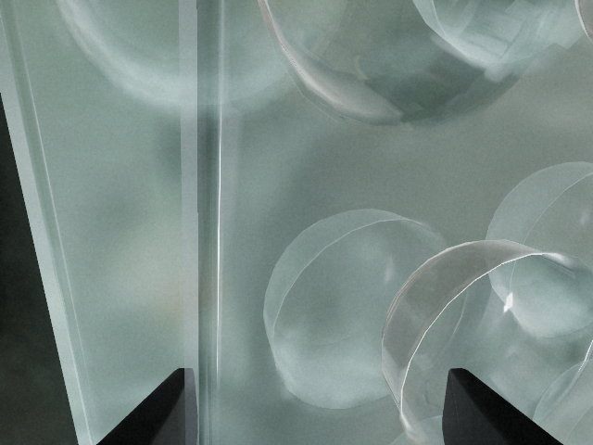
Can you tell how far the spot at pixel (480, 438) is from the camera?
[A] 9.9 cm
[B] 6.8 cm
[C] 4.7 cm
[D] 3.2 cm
A
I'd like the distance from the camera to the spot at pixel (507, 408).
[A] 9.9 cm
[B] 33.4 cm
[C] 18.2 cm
A
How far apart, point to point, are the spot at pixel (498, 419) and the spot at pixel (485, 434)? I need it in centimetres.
0.4 cm
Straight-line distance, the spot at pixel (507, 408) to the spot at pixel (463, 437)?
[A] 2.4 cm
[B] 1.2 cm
B
